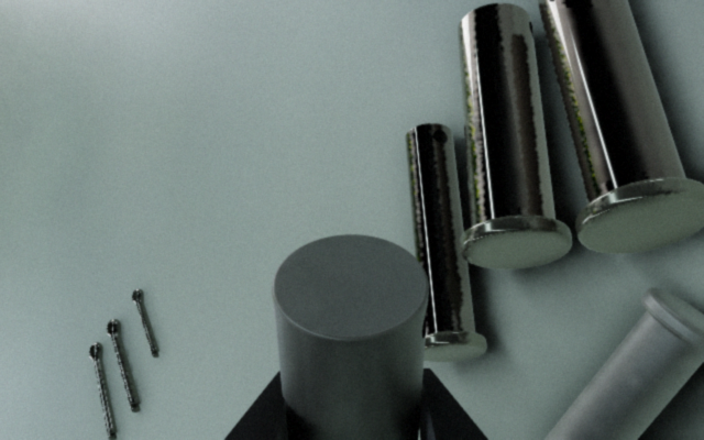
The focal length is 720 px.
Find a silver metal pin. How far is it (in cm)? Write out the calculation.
Position in the image: (499, 34)
Endpoints: (514, 4), (515, 268)
Apparent size = sqrt((515 - 514)**2 + (268 - 4)**2) = 264 px
Physical size ~ 6.7 cm
Depth = focal length * physical size / apparent size = 720 * 6.7 / 264 = 18.3 cm
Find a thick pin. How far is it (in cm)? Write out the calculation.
Position in the image: (333, 307)
Endpoints: (276, 337), (425, 337)
Apparent size = 425 - 276 = 149 px
Physical size ~ 1.8 cm
Depth = focal length * physical size / apparent size = 720 * 1.8 / 149 = 8.7 cm
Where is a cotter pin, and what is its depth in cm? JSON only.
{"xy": [144, 316], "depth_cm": 31.4}
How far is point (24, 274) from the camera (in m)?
0.444
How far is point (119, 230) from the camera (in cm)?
35.9
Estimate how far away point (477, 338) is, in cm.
17.3
